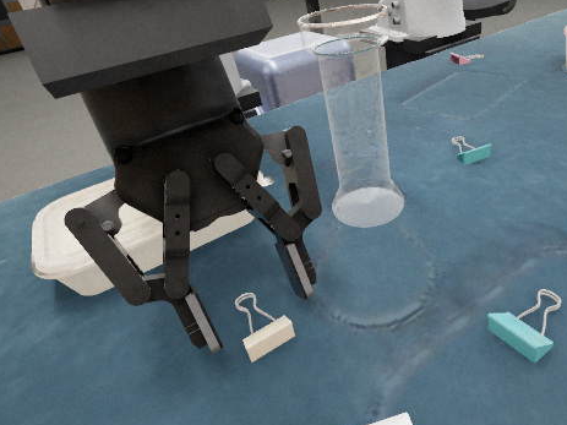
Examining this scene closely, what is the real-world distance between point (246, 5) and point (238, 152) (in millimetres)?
88

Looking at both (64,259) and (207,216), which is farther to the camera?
(64,259)

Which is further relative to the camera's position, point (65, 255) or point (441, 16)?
point (441, 16)

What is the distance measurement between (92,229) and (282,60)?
2.111 feet

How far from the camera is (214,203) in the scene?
242 millimetres

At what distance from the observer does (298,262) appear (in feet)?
0.848

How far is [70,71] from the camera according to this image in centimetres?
15.8

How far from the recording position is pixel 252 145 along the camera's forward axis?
9.71 inches

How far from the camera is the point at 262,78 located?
80.2 centimetres

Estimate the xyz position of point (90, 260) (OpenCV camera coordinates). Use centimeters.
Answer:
(-13.7, 3.3, 32.6)

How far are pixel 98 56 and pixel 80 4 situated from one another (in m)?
0.019

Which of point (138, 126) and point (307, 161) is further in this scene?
point (307, 161)

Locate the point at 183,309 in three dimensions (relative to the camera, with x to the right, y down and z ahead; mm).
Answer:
(-54, 53, 244)

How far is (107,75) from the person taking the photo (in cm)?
17.0

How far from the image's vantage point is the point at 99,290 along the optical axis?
1.160ft

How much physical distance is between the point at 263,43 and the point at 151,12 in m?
0.804

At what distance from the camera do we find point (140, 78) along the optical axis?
204 mm
